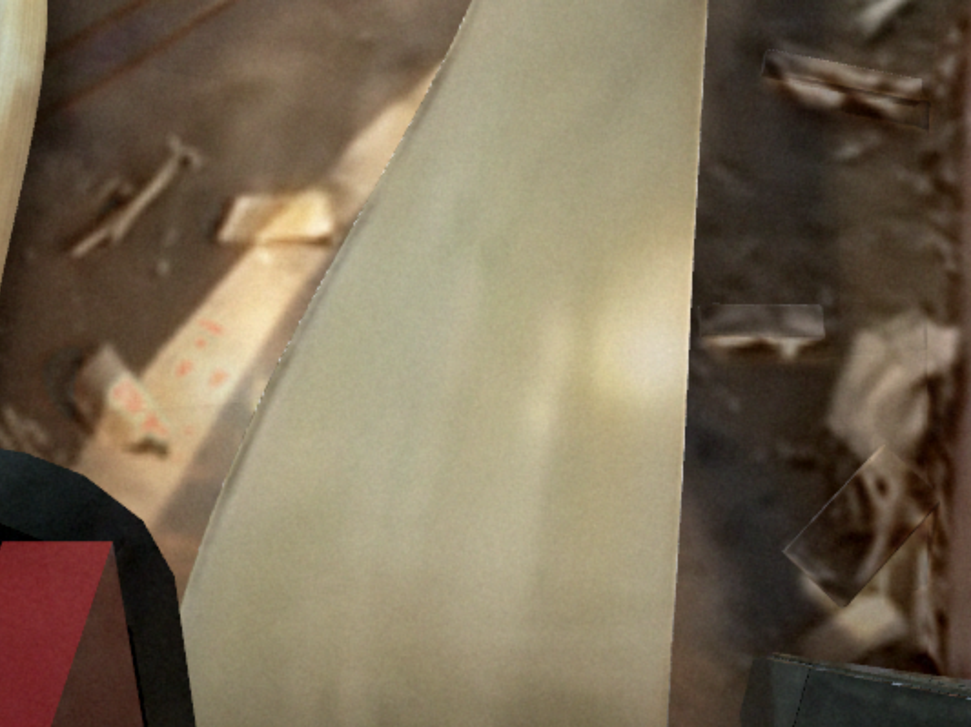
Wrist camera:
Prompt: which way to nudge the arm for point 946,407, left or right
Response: Right.

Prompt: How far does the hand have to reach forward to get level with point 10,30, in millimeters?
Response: 86 millimeters.

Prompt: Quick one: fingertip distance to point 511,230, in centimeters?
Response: 5.5 centimeters.

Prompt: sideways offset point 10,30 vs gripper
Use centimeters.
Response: 6.5 centimeters left.

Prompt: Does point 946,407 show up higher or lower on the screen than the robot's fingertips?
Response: Higher.

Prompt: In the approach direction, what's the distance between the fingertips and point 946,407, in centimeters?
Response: 5.7 centimeters.

